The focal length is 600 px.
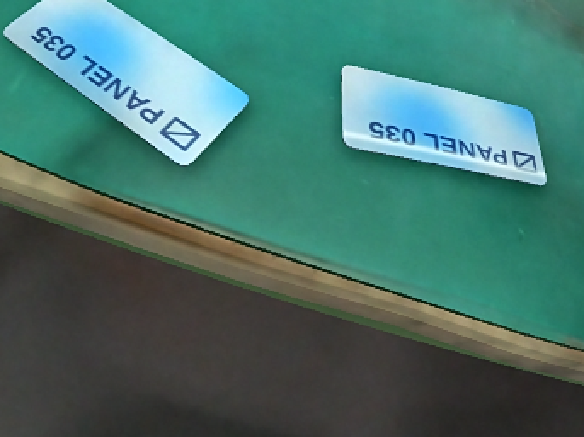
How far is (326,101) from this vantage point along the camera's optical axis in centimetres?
20.6

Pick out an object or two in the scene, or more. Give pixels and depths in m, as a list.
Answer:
- white-blue panel [205,101]: 0.190 m

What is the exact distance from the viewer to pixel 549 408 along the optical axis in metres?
0.998

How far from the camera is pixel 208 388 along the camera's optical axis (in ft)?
2.847

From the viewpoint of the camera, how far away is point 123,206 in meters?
0.171

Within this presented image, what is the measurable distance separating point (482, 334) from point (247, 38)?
0.131 m

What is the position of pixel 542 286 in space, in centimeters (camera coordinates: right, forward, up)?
(8.7, 19.6, -2.4)

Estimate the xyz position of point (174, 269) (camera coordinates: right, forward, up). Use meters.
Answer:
(-0.185, 0.935, -0.081)

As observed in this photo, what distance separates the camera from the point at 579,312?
196 millimetres

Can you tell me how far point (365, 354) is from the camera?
0.957 meters

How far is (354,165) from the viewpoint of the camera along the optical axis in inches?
7.74

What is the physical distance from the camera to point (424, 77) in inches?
8.82

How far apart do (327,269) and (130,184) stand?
0.064m
